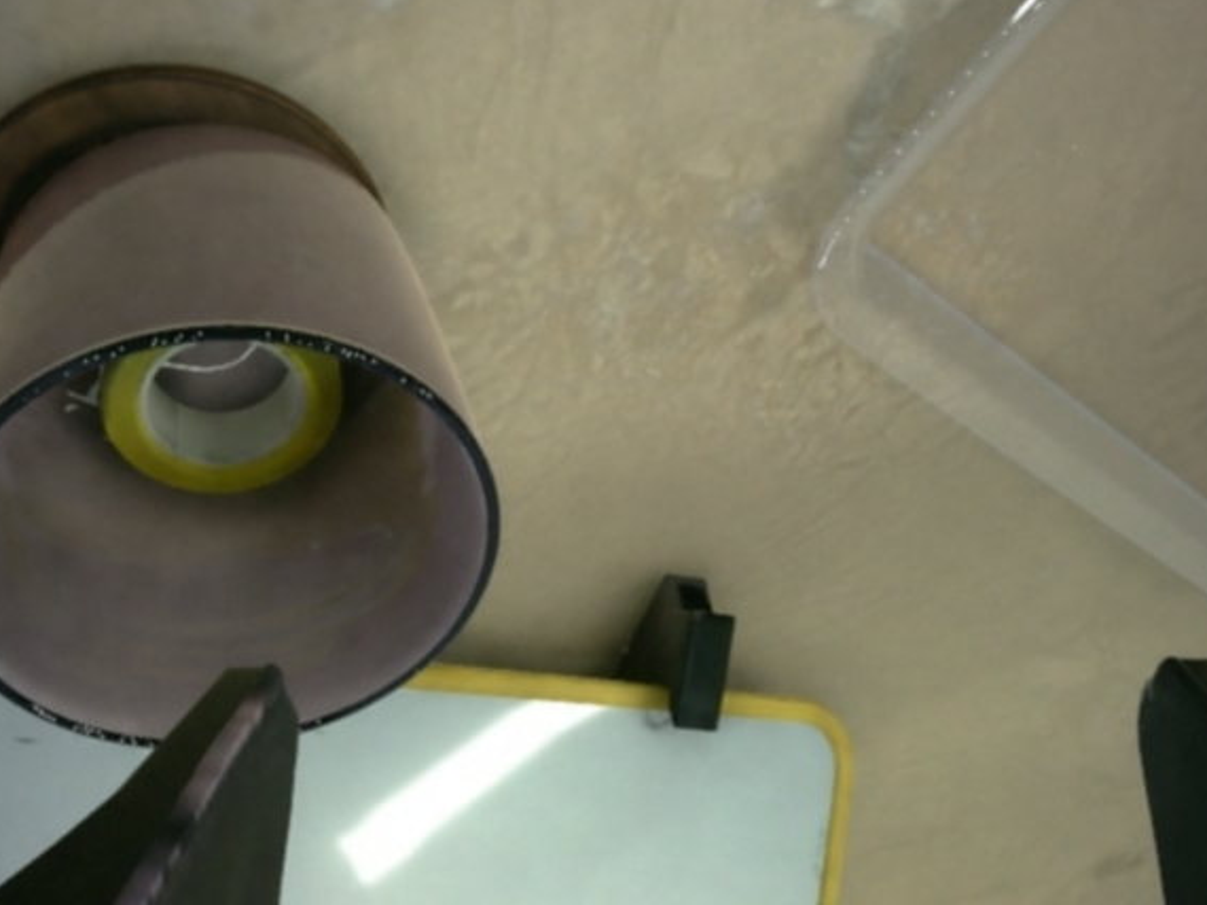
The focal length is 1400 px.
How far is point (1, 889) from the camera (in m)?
0.108
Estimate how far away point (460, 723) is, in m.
0.356
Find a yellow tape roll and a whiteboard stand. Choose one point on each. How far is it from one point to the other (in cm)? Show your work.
Yellow tape roll: pixel (202, 454), depth: about 29.0 cm
Whiteboard stand: pixel (689, 664), depth: about 36.9 cm
Offset in the image plane: about 11.8 cm
Depth offset = 36.9 - 29.0 = 7.9 cm
Distance = sqrt(offset in the image plane^2 + depth offset^2) = sqrt(11.8^2 + 7.9^2) = 14.2 cm
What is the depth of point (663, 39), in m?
0.300
